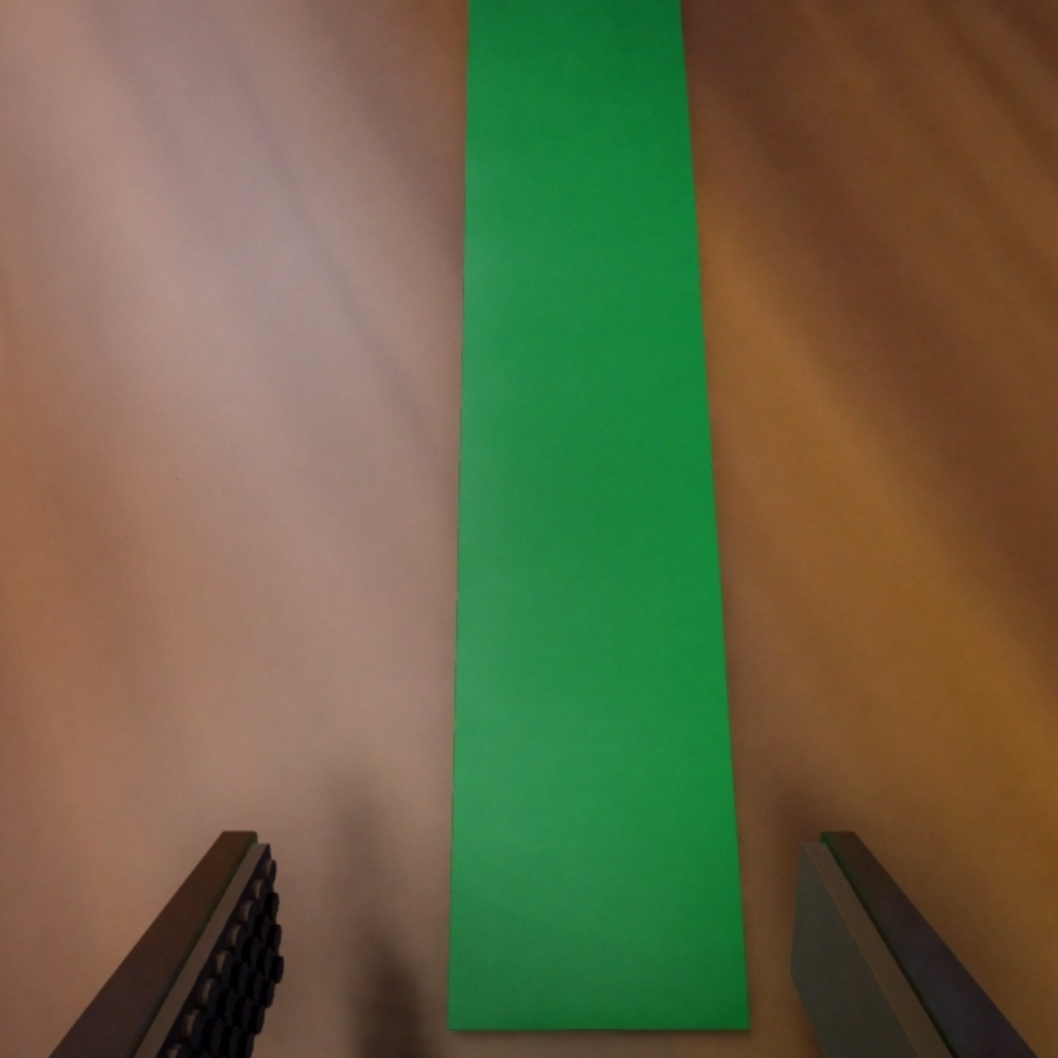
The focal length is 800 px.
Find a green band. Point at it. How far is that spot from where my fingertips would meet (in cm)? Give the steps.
Where the fingertips would meet: pixel (538, 865), depth ≈ 11.5 cm
Green band: pixel (565, 690), depth ≈ 14.7 cm
Forward = object depth - fingertip depth = 14.7 - 11.5 = 3.2 cm
Right of the fingertips ≈ 0.5 cm
Down from the fingertips ≈ -1.9 cm
Distance = sqrt(forward^2 + right^2 + down^2) = sqrt(3.2^2 + 0.5^2 + (-1.9)^2) = 3.8 cm
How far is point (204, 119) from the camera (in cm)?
18.3
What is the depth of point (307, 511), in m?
0.159
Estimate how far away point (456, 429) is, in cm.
16.3
